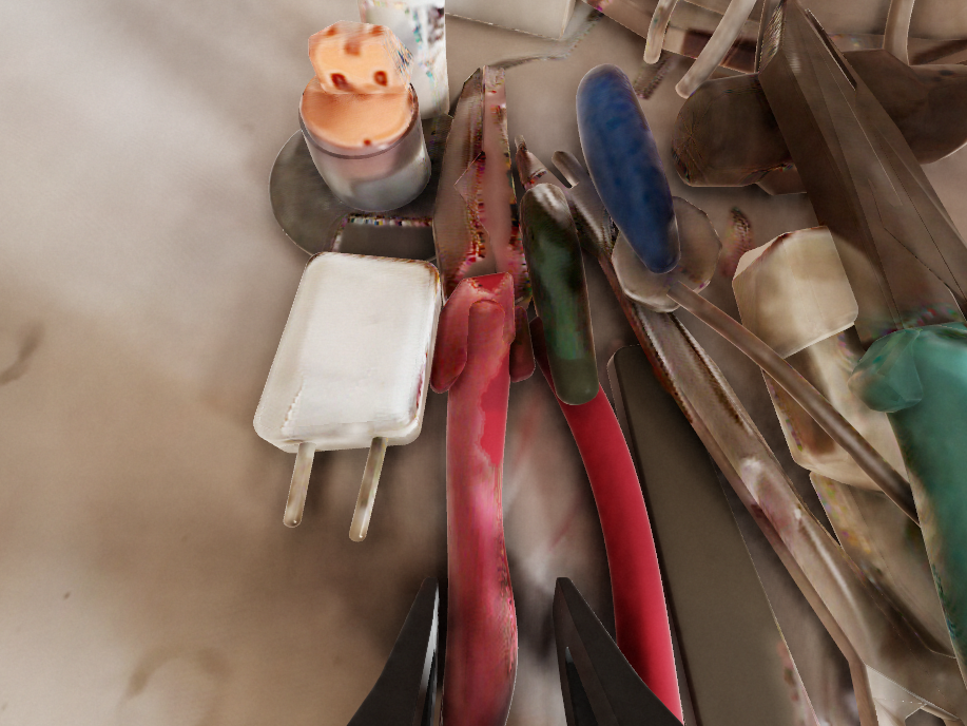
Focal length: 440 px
On which side, left or right, of the fingers is the blue handled screwdriver at pixel column 616, row 130? Tell me briefly.
=> Looks like right.
Does the end effector have to travel left to line up with the white adapter?
=> Yes.
What distance is the dark green handle at pixel column 547, row 264 from the camera at? Answer in cm. Answer in a sentence.
=> The dark green handle at pixel column 547, row 264 sits about 13.6 cm away.
The gripper must shift which way to line up with the dark green handle at pixel column 547, row 264, left or right? Tell me briefly.
=> Easy: right.
So is the spot at pixel column 591, row 477 left of the fingers, or right of them? Tell me briefly.
=> Hmm, right.
